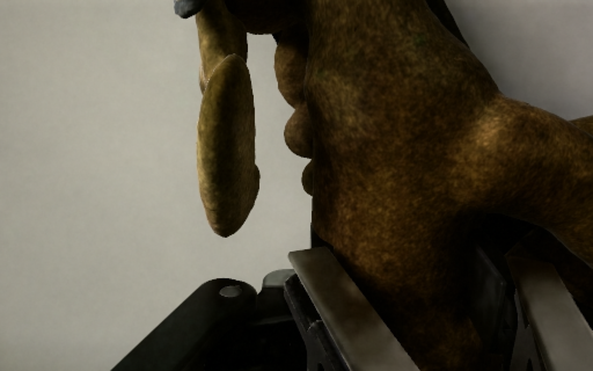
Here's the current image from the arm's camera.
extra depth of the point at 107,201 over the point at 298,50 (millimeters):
77
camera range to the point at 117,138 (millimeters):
232
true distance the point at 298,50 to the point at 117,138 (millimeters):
107
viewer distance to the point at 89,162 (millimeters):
236
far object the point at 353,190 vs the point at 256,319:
point at 353,190
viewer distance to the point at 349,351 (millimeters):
87
